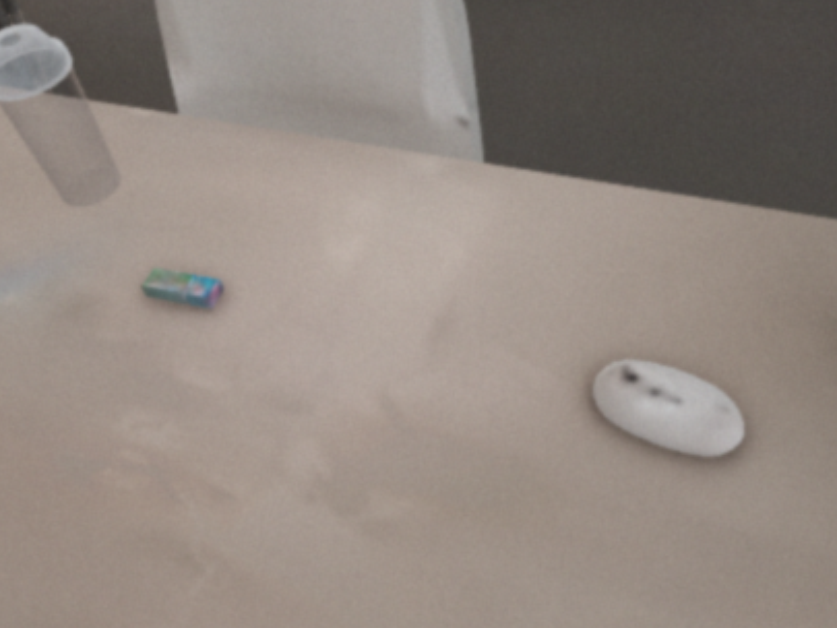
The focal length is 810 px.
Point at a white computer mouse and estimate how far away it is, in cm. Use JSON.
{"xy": [674, 422], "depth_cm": 63.6}
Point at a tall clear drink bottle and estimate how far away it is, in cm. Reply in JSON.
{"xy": [81, 141], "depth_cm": 90.5}
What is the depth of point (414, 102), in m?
1.09
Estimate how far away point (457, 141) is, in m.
1.09
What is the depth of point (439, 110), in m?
1.07
